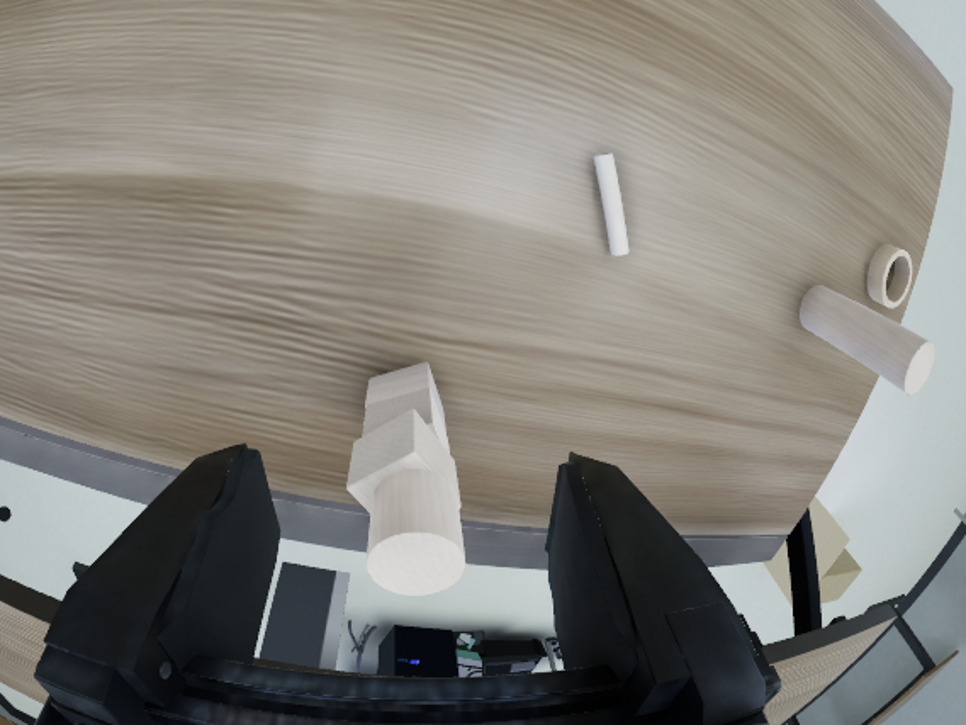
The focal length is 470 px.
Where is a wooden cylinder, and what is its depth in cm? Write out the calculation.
Pixel: (425, 518)
Edge pixels: (368, 532), (461, 532)
Size in the image = 461 − 368 = 93 px
Physical size ≈ 2.7 cm
Distance from the camera = focal length × physical size / size in the image = 470 × 2.7 / 93 = 13.6 cm
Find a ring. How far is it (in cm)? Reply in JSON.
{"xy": [875, 274], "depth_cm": 20.8}
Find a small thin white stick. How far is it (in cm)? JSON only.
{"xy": [615, 223], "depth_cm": 19.7}
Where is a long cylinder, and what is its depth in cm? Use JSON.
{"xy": [834, 314], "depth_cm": 19.7}
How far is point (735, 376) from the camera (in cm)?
24.4
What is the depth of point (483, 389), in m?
0.242
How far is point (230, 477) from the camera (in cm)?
7.0
